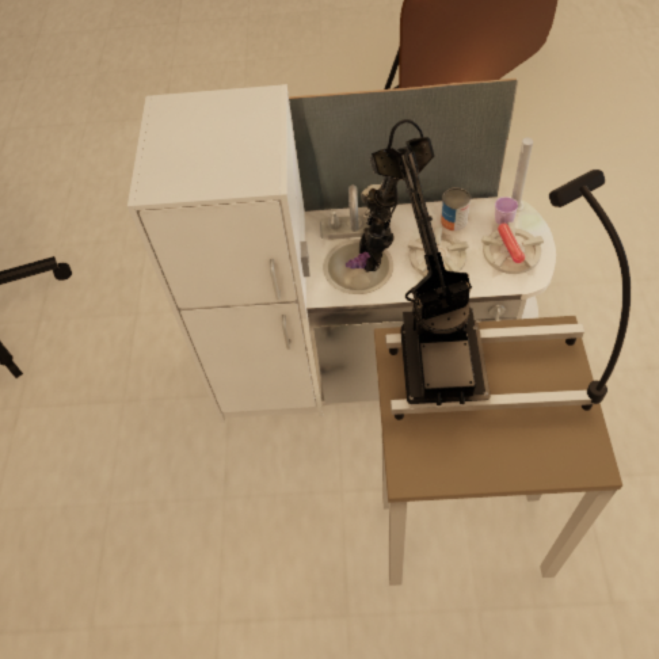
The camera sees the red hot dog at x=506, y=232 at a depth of 161cm.
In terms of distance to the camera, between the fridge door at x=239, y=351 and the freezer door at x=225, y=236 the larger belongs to the fridge door.
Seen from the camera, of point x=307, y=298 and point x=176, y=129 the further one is point x=307, y=298.
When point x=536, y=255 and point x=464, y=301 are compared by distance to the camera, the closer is point x=464, y=301.
